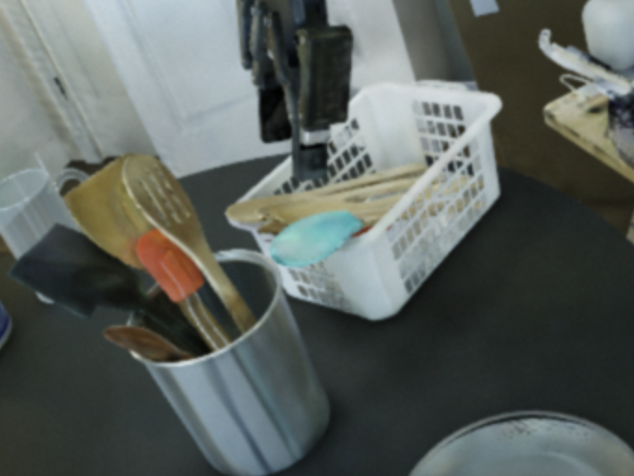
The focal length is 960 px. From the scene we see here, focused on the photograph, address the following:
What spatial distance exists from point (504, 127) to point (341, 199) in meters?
1.279

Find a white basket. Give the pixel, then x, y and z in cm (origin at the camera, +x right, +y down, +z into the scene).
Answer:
(385, 283), at (7.0, 4.6, 97.3)

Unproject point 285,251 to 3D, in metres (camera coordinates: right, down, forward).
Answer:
(-0.029, 0.013, 0.893)

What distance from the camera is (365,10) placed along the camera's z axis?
8.009 feet

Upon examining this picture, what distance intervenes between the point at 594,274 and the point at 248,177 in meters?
0.540

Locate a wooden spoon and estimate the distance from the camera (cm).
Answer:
(123, 333), 79.0 cm

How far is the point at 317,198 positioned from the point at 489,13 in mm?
1140

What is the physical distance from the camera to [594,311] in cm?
91.4

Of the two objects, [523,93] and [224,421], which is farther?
[523,93]

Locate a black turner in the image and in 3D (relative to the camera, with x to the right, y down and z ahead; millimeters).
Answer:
[56,259], at (-233, 19, 866)

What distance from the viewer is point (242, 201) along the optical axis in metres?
1.036

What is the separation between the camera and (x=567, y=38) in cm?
198.7

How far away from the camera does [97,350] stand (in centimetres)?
112.1

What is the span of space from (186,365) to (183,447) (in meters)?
0.191

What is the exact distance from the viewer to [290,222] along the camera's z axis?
3.083 ft

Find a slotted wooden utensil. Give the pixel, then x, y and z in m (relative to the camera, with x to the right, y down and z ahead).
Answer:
(170, 211), at (-0.134, -0.025, 0.881)

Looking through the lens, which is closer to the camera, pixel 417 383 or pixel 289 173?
pixel 417 383

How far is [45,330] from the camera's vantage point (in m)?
1.189

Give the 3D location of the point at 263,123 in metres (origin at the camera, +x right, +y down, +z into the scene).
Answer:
(-0.036, -0.077, 0.650)

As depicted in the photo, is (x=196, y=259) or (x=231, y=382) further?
(x=196, y=259)

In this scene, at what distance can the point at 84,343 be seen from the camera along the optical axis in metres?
1.141
